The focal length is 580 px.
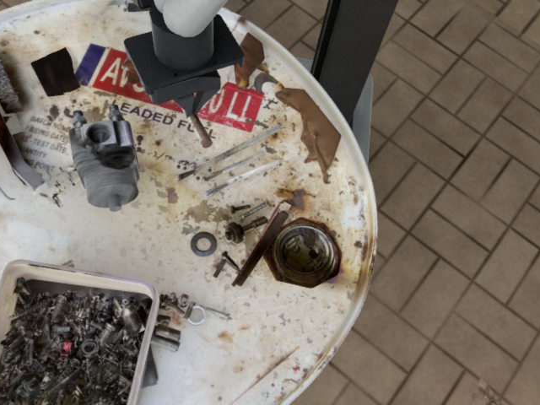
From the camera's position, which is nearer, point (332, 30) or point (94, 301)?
point (94, 301)

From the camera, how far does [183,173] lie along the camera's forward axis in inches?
26.72

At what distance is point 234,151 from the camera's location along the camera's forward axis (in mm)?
695

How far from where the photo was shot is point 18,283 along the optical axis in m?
0.574

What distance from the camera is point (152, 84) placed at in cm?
54.3

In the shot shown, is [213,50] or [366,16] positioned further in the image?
[366,16]

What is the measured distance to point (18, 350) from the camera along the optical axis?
1.867 feet

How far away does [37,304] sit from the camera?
582 millimetres

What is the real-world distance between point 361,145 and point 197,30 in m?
1.041

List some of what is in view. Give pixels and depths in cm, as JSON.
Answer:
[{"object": "dark reddish-brown bar", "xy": [245, 270], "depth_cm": 63.2}, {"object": "thin reddish-brown tube", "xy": [207, 139], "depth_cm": 62.7}]

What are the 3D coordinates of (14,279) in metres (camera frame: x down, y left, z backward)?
(0.076, 0.252, -0.582)

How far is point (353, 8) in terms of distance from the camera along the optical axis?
105.7 centimetres

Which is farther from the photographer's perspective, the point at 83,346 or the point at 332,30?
the point at 332,30

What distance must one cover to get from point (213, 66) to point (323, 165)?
0.205 meters

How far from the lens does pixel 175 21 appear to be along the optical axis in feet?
1.652

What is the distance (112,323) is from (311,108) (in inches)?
13.94

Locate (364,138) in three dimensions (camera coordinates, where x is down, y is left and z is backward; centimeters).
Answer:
(-16.7, -24.9, -152.2)

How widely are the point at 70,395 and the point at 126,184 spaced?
20.8 cm
